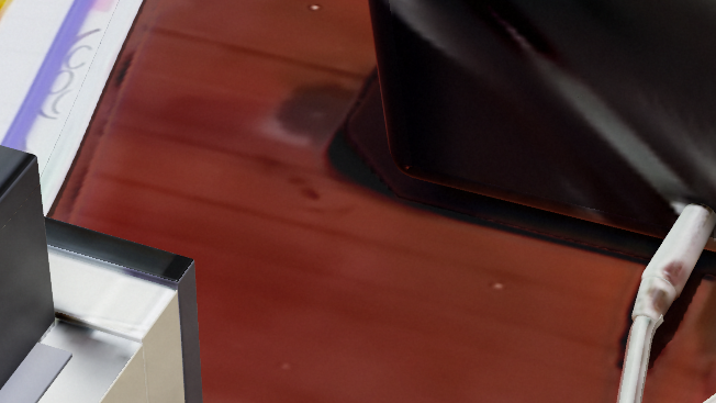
Question: In this picture, how far from the camera is the white cable seen at (675, 266) (cm)? Format: JSON
Answer: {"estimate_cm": 55.0}

Question: As seen in the photo, which lies farther from the camera: the surface at (146, 387) or the surface at (89, 0)? Format: JSON
Answer: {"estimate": "surface at (89, 0)"}

Question: Straight-line distance, the surface at (146, 387) to the white cable seen at (675, 266) (cm)? Format: JSON
Answer: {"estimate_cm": 18.9}

Question: Given the surface at (144, 361) and the surface at (692, 64), return the one farther from the camera. Format: JSON
Answer: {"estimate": "surface at (692, 64)"}

Question: Is the surface at (102, 329) nearer to the point the photo was taken from than the surface at (655, 175)? Format: JSON
Answer: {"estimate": true}

Question: distance camera the surface at (604, 38)
I need it in cm. Format: JSON
Answer: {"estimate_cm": 54.7}

